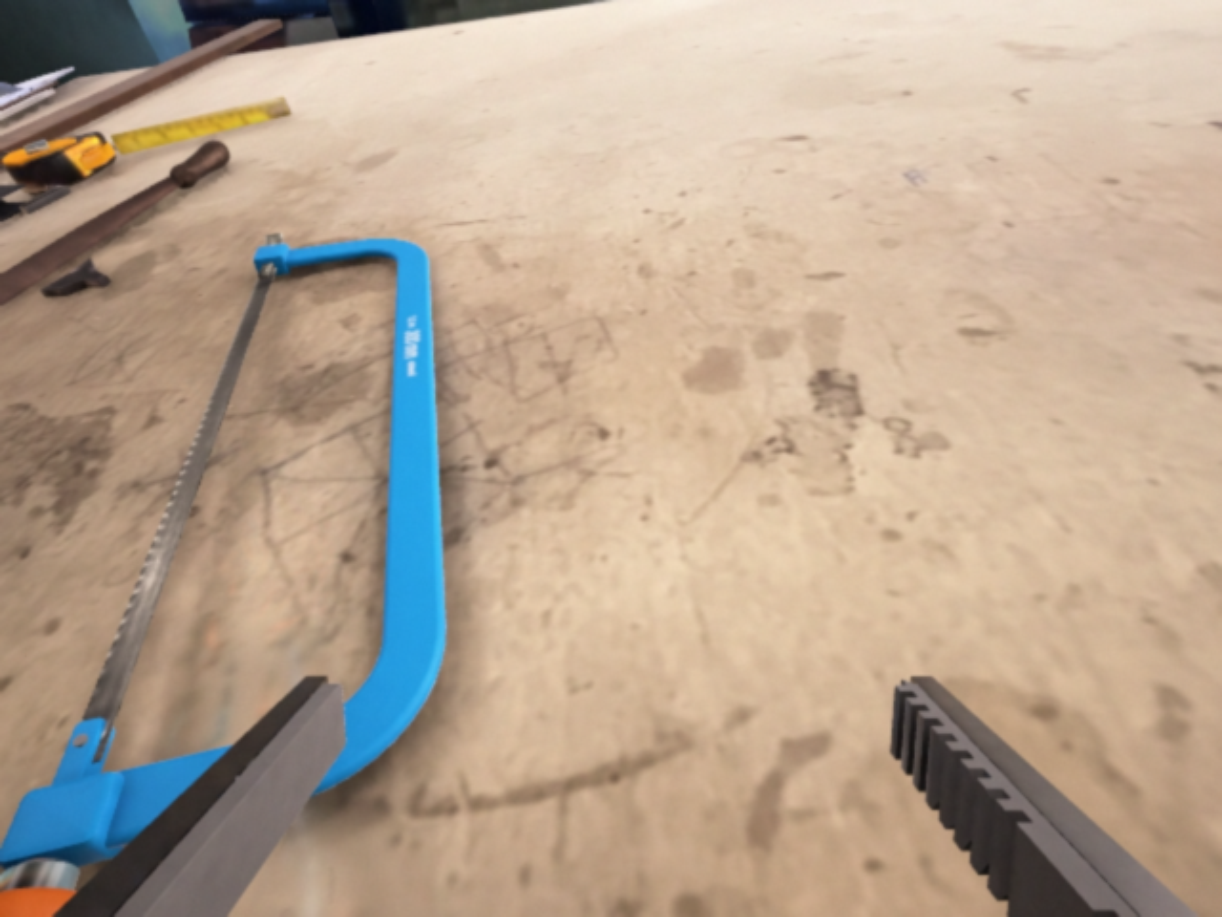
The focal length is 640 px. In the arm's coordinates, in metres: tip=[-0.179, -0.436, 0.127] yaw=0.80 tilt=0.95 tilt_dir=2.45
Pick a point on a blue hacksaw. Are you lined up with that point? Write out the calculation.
Blue hacksaw: at (33, 849)
Going straight down, the gripper lands at: (649, 845)
Error right in the picture ≈ -0.145 m
Error up in the picture ≈ -0.003 m
Picture right, in the arm's axes = (cos(yaw), sin(yaw)) = (cos(0.80), sin(0.80)) = (0.697, 0.717)
Picture up, in the arm's axes = (-sin(yaw), cos(yaw)) = (-0.717, 0.697)
Move = error right · picture right + error up · picture up = -0.145 · (0.697, 0.717) + (-0.003) · (-0.717, 0.697) = (-0.099, -0.106) m
Goal = tip + move = (-0.179, -0.436) + (-0.099, -0.106) = (-0.278, -0.542) m
Distance to move = √((-0.099)² + (-0.106)²) = 0.145 m
Lined up (within 0.02 m)? 0.145 ≥ 0.02, so no
